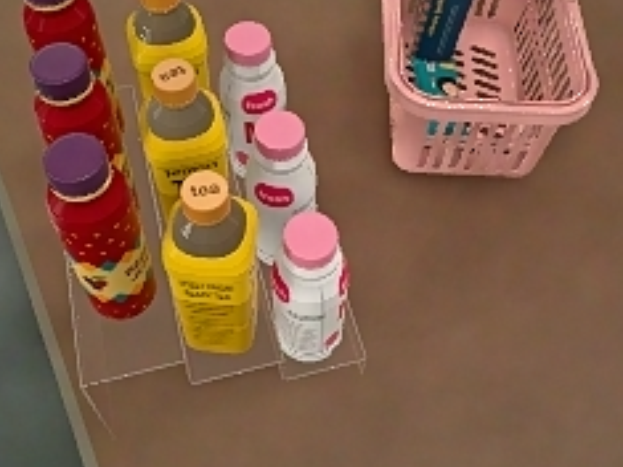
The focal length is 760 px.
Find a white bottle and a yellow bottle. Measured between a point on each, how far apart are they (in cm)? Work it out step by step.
White bottle: pixel (319, 277), depth ≈ 55.3 cm
Yellow bottle: pixel (221, 290), depth ≈ 52.8 cm
Gap in the image plane ≈ 6.9 cm
Depth gap = 55.3 - 52.8 = 2.5 cm
Total distance = √(gap in the image plane² + depth gap²) = √(6.9² + 2.5²) = 7.3 cm
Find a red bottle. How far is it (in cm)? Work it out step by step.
Position in the image: (86, 195)
Edges: (63, 242), (134, 209)
Apparent size = √((134 - 63)² + (242 - 209)²) = 78 px
Actual size ≈ 4.9 cm
Depth = focal length · actual size / apparent size = 760 · 4.9 / 78 = 47.7 cm
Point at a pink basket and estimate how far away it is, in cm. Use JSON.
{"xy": [481, 33], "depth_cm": 97.8}
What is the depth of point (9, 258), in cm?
157.1
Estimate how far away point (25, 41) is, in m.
0.950
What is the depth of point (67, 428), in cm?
138.4
